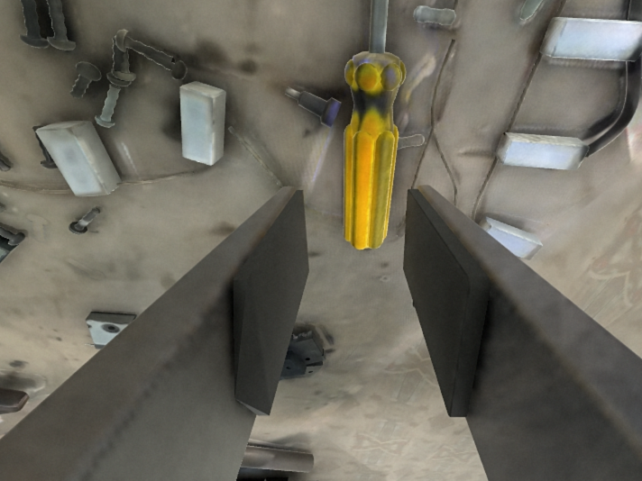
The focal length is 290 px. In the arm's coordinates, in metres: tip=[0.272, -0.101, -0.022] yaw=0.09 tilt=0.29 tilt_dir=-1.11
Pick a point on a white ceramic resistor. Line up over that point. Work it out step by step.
White ceramic resistor: pixel (83, 143)
Where the gripper would land: (350, 199)
Gap right in the image ~ -0.082 m
Gap up in the image ~ 0.024 m
Image right, in the arm's axes = (cos(yaw), sin(yaw)) = (cos(0.09), sin(0.09)) = (0.996, 0.090)
Image up, in the arm's axes = (-sin(yaw), cos(yaw)) = (-0.090, 0.996)
Move = gap right * image right + gap up * image up = -0.082 * (0.996, 0.090) + 0.024 * (-0.090, 0.996) = (-0.084, 0.017) m
Goal = tip + move = (0.272, -0.101) + (-0.084, 0.017) = (0.188, -0.084) m
Distance to move = sqrt((-0.084)**2 + 0.017**2) = 0.086 m
Lined up to begin with (within 0.02 m)? 0.086 >= 0.02, so no
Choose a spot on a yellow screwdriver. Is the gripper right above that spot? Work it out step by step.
Yellow screwdriver: pixel (373, 131)
Where the gripper would land: (350, 199)
Gap right in the image ~ 0.007 m
Gap up in the image ~ 0.026 m
Image right, in the arm's axes = (cos(yaw), sin(yaw)) = (cos(0.09), sin(0.09)) = (0.996, 0.090)
Image up, in the arm's axes = (-sin(yaw), cos(yaw)) = (-0.090, 0.996)
Move = gap right * image right + gap up * image up = 0.007 * (0.996, 0.090) + 0.026 * (-0.090, 0.996) = (0.005, 0.027) m
Goal = tip + move = (0.272, -0.101) + (0.005, 0.027) = (0.277, -0.074) m
Distance to move = sqrt(0.005**2 + 0.027**2) = 0.027 m
Lined up (within 0.02 m)? 0.027 >= 0.02, so no
